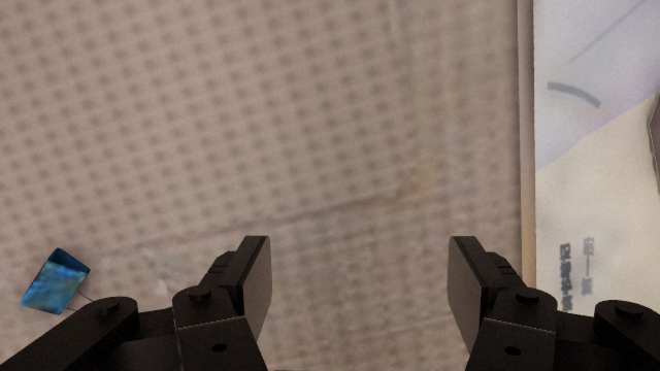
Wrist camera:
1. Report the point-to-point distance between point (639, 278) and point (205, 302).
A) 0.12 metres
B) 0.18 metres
B)
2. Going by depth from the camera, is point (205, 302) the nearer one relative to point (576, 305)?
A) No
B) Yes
B)
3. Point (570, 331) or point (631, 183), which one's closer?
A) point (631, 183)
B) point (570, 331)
B)
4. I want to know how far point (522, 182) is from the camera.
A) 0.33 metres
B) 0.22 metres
B)
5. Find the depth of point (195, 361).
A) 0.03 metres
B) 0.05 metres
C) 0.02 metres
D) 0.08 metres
D)
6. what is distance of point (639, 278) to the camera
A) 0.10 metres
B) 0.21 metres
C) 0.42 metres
B)
